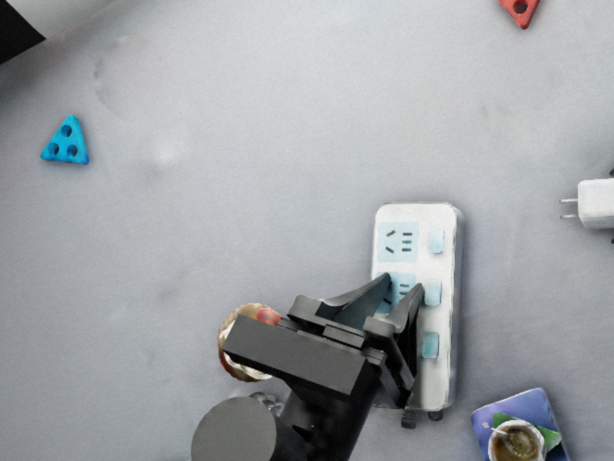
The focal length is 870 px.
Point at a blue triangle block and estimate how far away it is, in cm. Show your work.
Position in the image: (82, 159)
Opposite edges: (64, 162), (68, 115)
Size in pixels = √((68 - 64)² + (162 - 115)²) = 47 px
Real size ≈ 4.7 cm
Depth = focal length × real size / size in pixels = 870 × 4.7 / 47 = 87.0 cm
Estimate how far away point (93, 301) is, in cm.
82.8
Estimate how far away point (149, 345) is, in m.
0.803
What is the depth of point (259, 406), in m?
0.524
